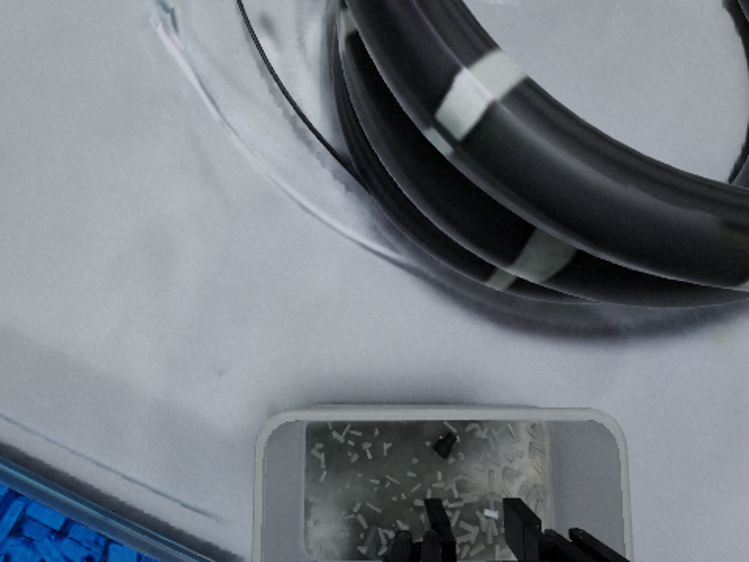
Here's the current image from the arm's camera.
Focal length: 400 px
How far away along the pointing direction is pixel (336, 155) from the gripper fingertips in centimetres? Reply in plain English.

That'd be 6.0cm.

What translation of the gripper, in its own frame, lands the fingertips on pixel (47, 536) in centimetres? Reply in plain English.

Pixel (47, 536) is 23.5cm left, 4.4cm down and 7.3cm forward.

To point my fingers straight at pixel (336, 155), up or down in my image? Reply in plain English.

Up, in the camera frame.

